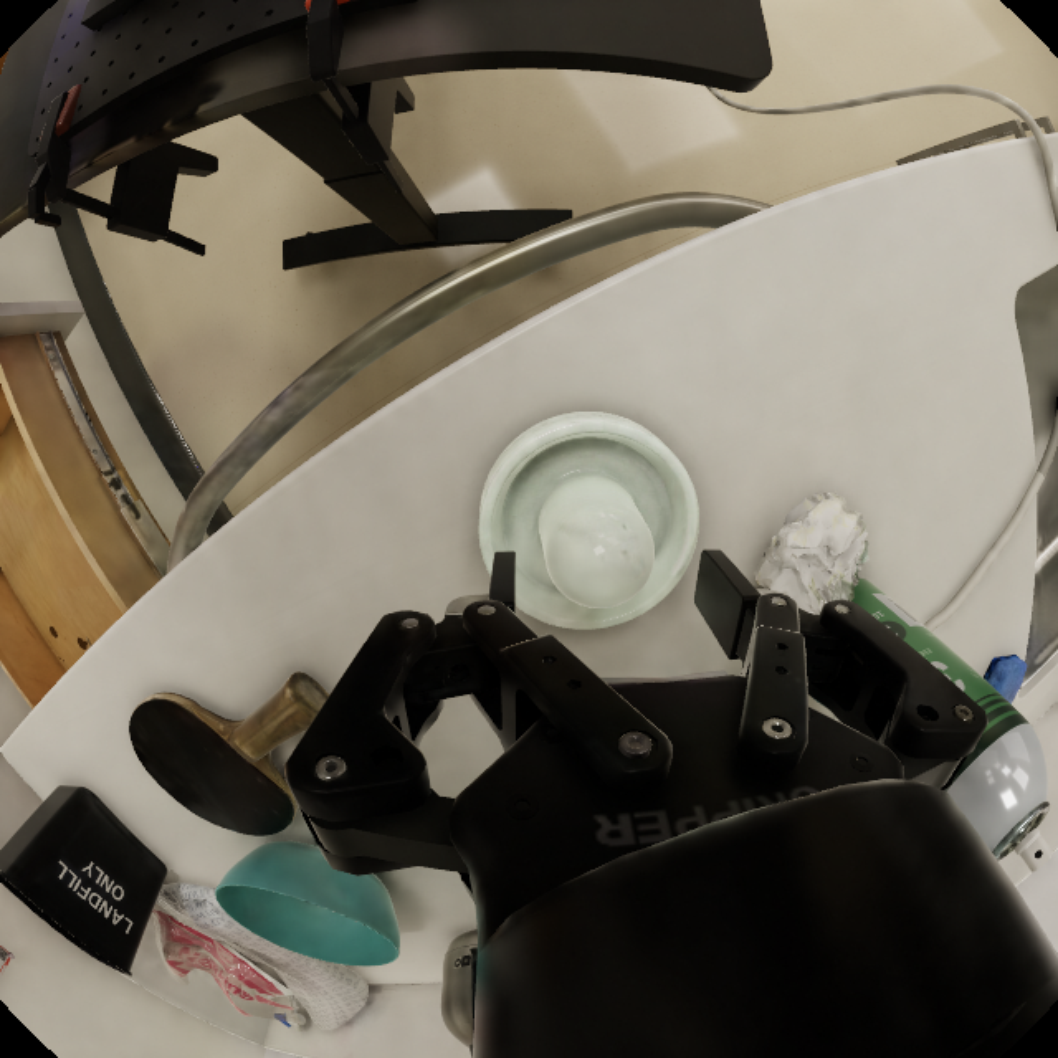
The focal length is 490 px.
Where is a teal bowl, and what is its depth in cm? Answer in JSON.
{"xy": [295, 916], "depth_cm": 34.5}
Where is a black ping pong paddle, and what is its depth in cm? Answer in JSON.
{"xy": [242, 789], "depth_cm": 29.1}
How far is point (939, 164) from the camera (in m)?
0.16
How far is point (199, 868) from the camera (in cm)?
37.4
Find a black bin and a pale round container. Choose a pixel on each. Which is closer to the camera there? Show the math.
Black bin: at (85, 847), depth ≈ 28.4 cm
Pale round container: at (554, 503), depth ≈ 20.4 cm
Depths: 20.4 < 28.4
Closer: pale round container
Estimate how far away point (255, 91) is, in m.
0.16
